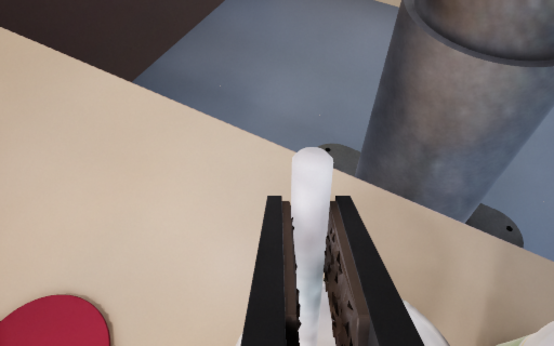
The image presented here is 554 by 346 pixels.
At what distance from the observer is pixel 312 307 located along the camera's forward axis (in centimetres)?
12.2

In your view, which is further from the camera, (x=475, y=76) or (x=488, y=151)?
(x=488, y=151)

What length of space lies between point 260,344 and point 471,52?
0.296 m

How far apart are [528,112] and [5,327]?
43.1 centimetres

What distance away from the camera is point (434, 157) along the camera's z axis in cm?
37.9

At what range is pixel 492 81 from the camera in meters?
0.299

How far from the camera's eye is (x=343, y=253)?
8.7 cm

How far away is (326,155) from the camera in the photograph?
0.319ft

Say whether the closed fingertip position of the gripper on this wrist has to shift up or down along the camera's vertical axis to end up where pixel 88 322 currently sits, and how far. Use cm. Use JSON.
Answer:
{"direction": "down", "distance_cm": 9.0}

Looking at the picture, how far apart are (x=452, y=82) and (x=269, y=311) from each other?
0.974 ft

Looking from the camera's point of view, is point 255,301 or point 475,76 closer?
point 255,301

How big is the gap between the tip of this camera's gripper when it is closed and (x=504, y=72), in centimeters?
25.2

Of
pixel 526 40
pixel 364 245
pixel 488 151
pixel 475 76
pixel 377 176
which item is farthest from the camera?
pixel 377 176

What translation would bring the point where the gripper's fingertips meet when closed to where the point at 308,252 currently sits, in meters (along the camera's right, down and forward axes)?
(0.000, 0.003, -0.007)

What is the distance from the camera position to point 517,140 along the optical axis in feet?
1.167

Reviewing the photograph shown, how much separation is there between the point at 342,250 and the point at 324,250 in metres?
0.024

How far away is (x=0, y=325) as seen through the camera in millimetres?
290

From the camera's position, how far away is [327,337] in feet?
0.848

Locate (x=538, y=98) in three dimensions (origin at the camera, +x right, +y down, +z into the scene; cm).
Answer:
(20.3, -5.8, 31.2)

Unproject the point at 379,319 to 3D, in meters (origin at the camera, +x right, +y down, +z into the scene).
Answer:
(0.017, 0.025, 0.068)

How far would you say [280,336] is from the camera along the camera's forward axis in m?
0.065

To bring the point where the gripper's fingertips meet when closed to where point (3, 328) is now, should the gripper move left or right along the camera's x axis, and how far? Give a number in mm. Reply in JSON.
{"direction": "left", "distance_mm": 206}

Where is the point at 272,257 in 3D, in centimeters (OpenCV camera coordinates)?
(-0.1, 1.8, 8.5)

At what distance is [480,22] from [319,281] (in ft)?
0.823

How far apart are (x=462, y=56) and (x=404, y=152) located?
0.123 meters

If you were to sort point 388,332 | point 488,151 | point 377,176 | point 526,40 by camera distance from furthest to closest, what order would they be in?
point 377,176 > point 488,151 > point 526,40 > point 388,332

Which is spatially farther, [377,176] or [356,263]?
[377,176]
